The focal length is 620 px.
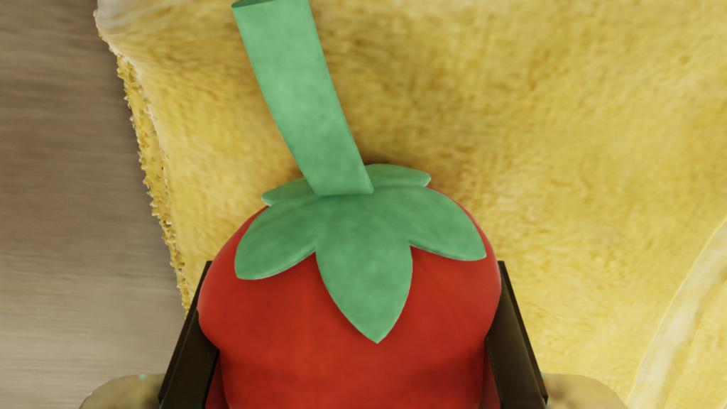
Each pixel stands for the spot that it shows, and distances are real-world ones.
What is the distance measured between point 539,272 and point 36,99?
0.124 metres

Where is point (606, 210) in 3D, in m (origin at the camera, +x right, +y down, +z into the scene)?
(0.052, 0.001, 0.132)

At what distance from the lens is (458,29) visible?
0.309 ft

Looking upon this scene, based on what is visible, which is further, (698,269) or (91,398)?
(698,269)

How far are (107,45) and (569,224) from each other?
0.354 ft

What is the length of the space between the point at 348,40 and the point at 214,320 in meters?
0.048

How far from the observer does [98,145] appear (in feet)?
0.492

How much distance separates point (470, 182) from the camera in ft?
0.399

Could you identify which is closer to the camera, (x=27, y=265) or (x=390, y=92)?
(x=390, y=92)

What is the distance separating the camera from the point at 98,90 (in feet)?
0.458

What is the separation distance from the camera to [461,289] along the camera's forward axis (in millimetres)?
94

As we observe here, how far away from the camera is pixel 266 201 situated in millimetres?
103

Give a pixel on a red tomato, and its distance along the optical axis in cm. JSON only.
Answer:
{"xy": [380, 246], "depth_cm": 9.0}

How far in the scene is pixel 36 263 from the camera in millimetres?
179

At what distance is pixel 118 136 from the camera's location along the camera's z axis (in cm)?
14.8

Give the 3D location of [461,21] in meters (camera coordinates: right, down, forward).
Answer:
(0.015, -0.028, 0.094)

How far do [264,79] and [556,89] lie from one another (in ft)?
0.171

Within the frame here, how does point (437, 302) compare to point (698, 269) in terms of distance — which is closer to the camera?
point (437, 302)
